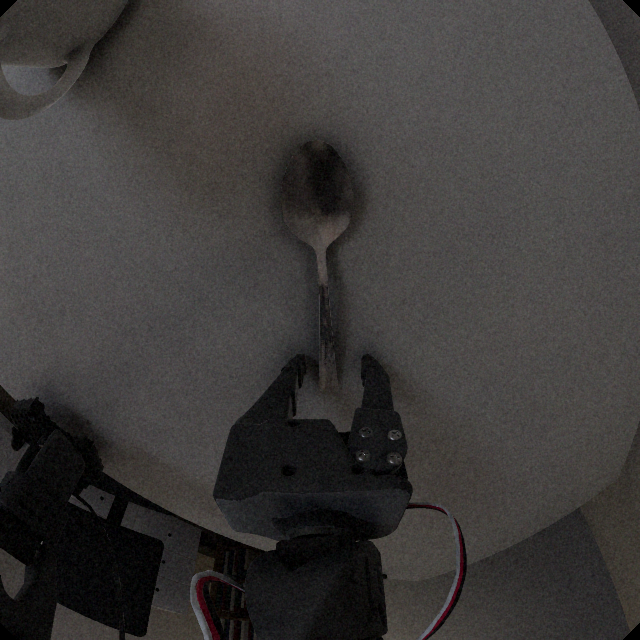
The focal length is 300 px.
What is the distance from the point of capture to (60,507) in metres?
0.128

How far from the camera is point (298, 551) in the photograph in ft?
0.236

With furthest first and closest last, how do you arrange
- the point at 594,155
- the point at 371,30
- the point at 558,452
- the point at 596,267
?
the point at 558,452
the point at 596,267
the point at 594,155
the point at 371,30

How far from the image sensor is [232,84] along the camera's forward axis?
10.3 centimetres

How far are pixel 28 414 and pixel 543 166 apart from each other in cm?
40.7

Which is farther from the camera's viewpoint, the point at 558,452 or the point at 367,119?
the point at 558,452

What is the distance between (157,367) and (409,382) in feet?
0.545

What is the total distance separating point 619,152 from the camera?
0.351 feet

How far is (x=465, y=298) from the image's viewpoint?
0.160 meters

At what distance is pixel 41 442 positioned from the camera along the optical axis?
16.3 cm

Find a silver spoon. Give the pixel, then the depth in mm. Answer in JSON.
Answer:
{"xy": [316, 199], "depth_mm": 129}

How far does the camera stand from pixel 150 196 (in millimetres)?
126

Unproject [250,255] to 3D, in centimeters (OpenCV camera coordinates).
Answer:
(-3.4, -3.2, 14.5)

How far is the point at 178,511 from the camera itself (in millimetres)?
295

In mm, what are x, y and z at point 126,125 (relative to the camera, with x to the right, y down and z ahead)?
(-95, -96, 106)

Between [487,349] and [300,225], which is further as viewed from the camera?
[487,349]

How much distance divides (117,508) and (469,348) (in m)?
1.295

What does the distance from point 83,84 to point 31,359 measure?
0.219 m
